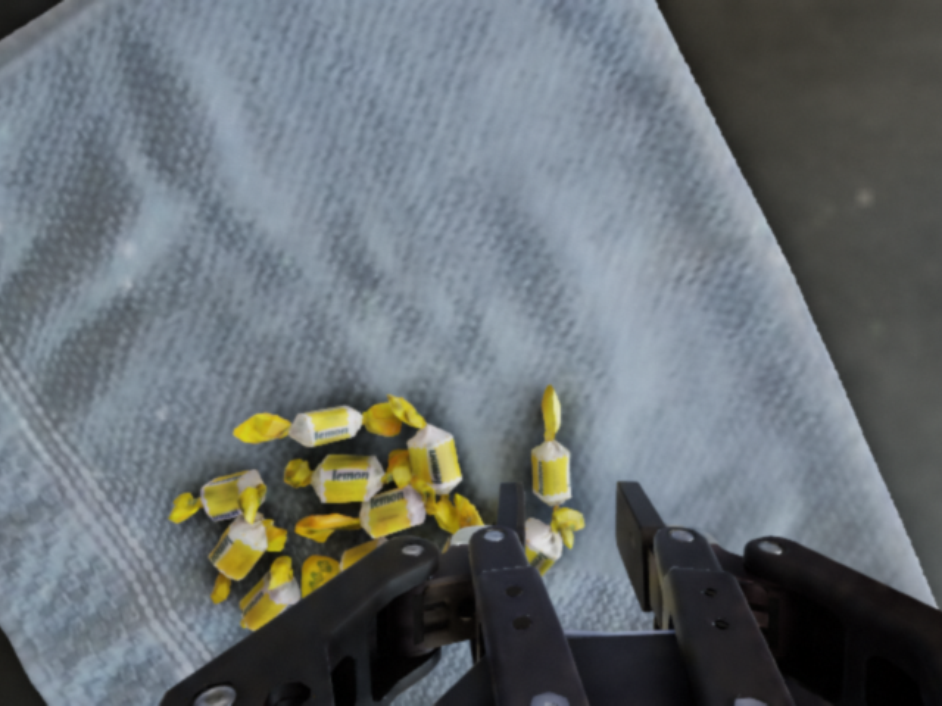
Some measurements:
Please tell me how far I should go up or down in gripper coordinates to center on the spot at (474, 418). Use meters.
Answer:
0.02 m up
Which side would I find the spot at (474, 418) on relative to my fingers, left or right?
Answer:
left
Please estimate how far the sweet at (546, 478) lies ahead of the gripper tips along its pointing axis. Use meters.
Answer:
about 0.02 m
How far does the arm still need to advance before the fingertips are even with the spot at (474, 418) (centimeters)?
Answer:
about 3 cm
